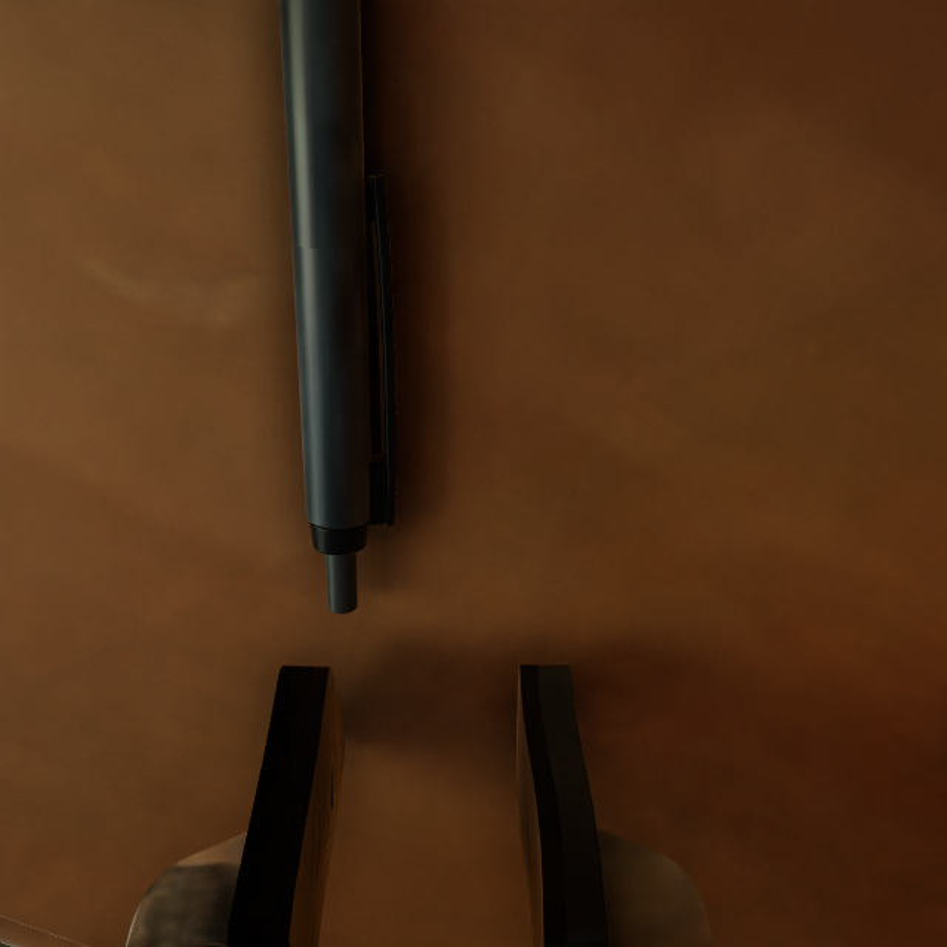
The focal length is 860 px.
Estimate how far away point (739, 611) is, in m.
0.13
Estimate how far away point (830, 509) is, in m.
0.12
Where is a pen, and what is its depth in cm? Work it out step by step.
Pixel: (321, 133)
Edges: (294, 307), (393, 302)
Apparent size = √((393 - 294)² + (307 - 302)²) = 99 px
Real size ≈ 1.2 cm
Distance from the camera = focal length · real size / apparent size = 860 · 1.2 / 99 = 10.4 cm
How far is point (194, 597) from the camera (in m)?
0.13
